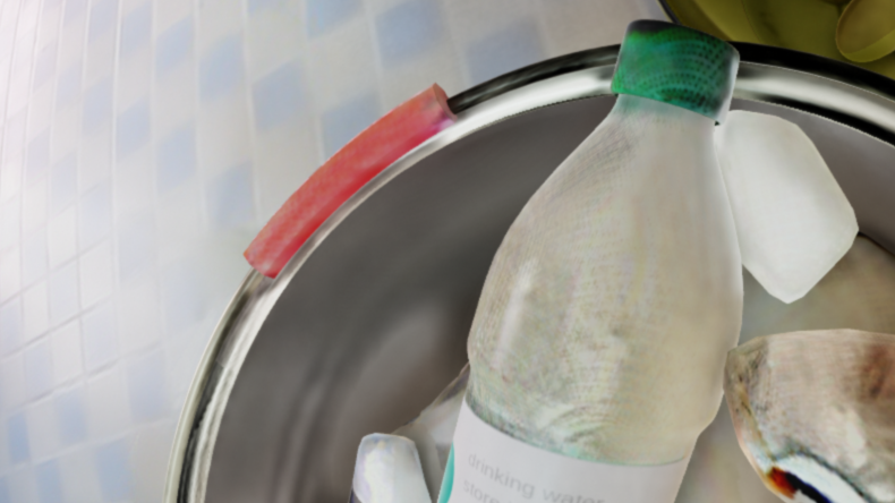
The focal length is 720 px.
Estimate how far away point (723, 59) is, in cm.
15.9
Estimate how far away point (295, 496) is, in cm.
27.7
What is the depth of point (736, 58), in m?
0.16
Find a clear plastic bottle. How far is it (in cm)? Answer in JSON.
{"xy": [637, 275], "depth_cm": 15.1}
